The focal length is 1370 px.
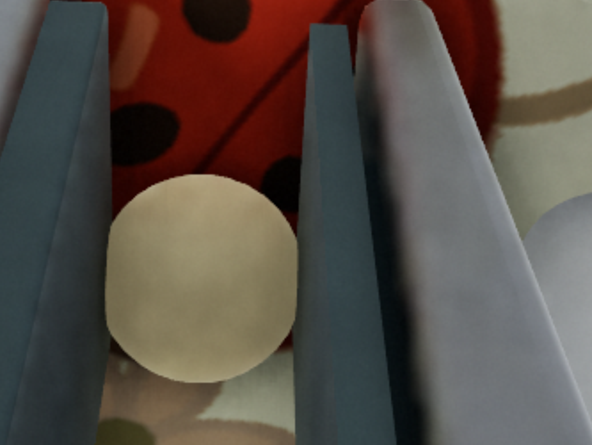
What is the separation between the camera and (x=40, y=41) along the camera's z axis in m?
0.07

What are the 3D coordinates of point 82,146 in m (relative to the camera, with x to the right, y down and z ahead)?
(-0.010, -0.004, 0.064)

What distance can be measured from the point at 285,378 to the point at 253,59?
0.074 ft

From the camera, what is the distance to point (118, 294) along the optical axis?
0.254ft

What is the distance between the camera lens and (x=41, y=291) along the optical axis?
0.05 m

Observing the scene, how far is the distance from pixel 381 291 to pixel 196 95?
0.03 metres

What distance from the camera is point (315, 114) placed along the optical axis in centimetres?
6.6

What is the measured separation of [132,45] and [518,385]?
4.3cm

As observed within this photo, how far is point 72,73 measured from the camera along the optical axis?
0.07m

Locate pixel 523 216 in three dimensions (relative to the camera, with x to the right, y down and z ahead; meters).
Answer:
(0.015, 0.000, 0.089)

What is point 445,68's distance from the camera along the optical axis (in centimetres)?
6.7

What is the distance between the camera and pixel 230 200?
7.8 centimetres

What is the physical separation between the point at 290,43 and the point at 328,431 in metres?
0.04

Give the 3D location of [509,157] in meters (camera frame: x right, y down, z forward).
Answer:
(0.014, -0.004, 0.087)

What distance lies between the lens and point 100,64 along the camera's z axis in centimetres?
7.1

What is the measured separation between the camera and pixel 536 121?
3.39 inches

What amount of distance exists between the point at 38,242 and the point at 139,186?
0.109 ft
